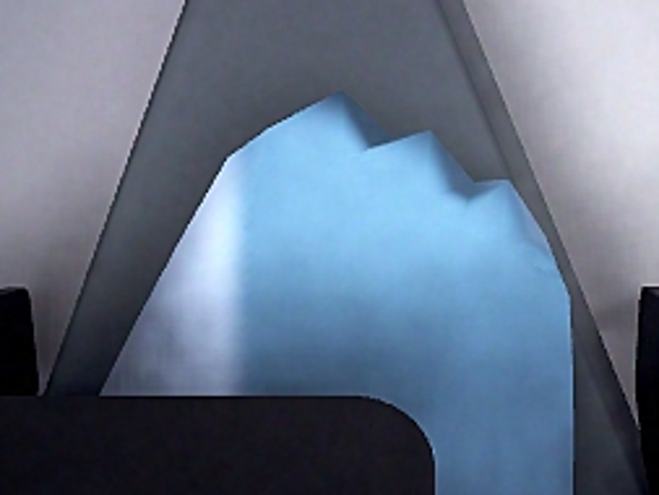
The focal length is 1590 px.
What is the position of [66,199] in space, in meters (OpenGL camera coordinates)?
(-0.032, 0.006, -0.196)

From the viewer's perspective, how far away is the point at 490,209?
0.154m

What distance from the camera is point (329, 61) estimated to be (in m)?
0.153

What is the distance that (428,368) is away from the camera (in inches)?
6.22

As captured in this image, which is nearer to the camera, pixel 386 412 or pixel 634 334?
pixel 386 412

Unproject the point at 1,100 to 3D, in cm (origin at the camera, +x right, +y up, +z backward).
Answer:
(-3.9, 1.8, -19.1)

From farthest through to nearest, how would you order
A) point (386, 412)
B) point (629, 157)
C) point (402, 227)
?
point (629, 157) > point (402, 227) > point (386, 412)

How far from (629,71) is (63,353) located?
0.072 m

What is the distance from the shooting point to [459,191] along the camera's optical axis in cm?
15.4

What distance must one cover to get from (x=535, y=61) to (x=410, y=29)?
0.123 feet

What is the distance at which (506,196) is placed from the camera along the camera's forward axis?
156mm

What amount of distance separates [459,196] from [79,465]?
2.26 inches

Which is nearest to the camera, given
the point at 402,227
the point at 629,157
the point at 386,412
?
the point at 386,412

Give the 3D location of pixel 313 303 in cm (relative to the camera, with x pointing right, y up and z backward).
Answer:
(-0.2, -0.5, -15.6)

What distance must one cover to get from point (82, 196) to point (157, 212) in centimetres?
3.7

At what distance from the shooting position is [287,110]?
15.5cm

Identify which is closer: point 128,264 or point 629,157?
point 128,264

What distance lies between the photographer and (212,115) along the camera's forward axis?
0.156 m

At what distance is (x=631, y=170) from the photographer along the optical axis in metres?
0.189

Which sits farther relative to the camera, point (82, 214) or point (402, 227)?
point (82, 214)

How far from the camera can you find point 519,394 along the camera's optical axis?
160 mm
